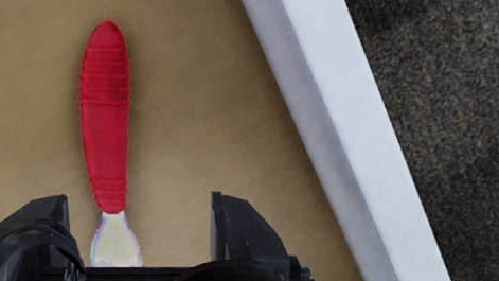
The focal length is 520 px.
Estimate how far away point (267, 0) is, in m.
0.145
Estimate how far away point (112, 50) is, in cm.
20.4
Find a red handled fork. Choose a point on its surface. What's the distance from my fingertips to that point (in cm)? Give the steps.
Where the fingertips would meet: at (140, 224), depth ≈ 18.0 cm
Red handled fork: at (104, 109), depth ≈ 21.1 cm
Forward = object depth - fingertip depth = 21.1 - 18.0 = 3.1 cm
Right of the fingertips ≈ -1.7 cm
Down from the fingertips ≈ -4.5 cm
Straight-line distance = sqrt(forward^2 + right^2 + down^2) = sqrt(3.1^2 + (-1.7)^2 + (-4.5)^2) = 5.7 cm
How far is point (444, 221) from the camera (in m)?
0.706
